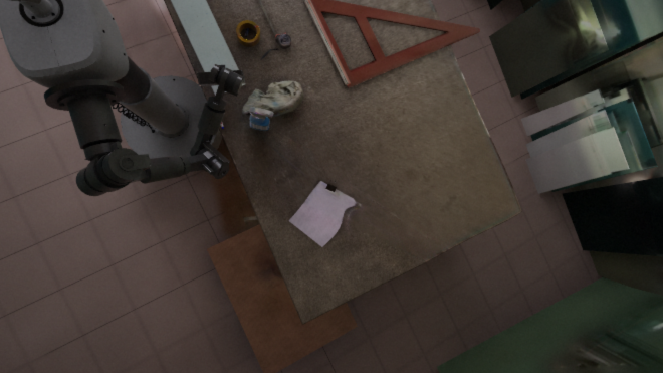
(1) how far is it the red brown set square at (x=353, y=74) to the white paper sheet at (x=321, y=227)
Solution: Approx. 2.4 ft
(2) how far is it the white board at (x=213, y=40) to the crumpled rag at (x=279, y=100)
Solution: Approx. 1.3 ft
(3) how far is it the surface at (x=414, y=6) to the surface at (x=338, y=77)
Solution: Approx. 1.9 ft
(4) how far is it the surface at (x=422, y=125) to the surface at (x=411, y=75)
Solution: Approx. 0.8 ft
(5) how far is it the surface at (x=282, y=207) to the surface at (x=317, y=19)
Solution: Approx. 3.0 ft
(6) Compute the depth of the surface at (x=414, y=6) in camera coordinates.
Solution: Approx. 5.7 ft
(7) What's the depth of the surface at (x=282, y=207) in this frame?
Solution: Approx. 5.2 ft
